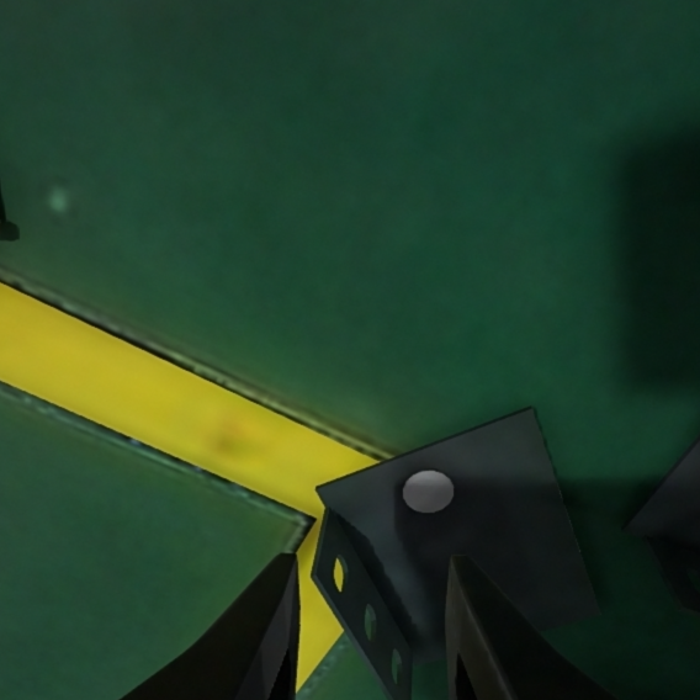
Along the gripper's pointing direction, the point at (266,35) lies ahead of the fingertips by four centimetres.
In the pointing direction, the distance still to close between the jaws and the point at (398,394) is four centimetres.
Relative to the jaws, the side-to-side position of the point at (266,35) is two centimetres to the left.
